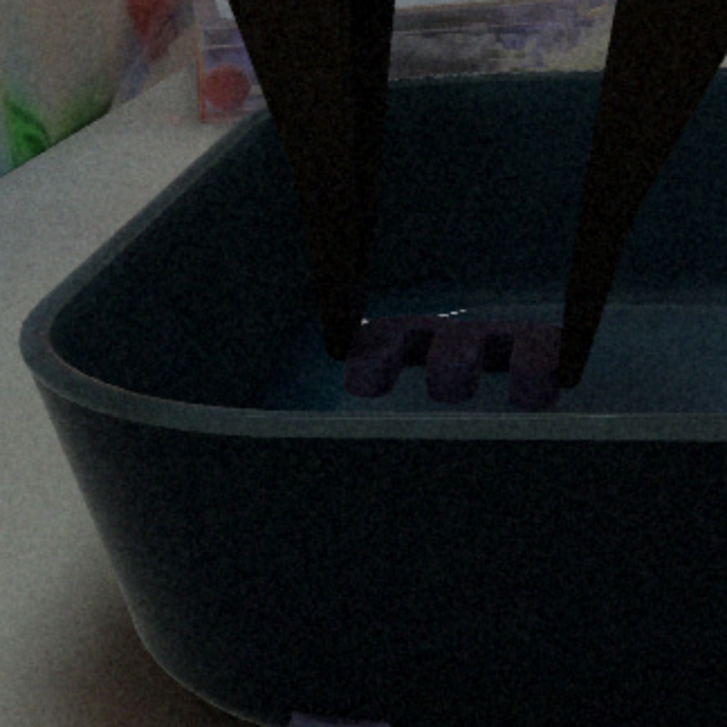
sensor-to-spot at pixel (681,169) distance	466 mm
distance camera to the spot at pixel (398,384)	424 mm
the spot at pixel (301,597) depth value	262 mm
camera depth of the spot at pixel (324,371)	430 mm
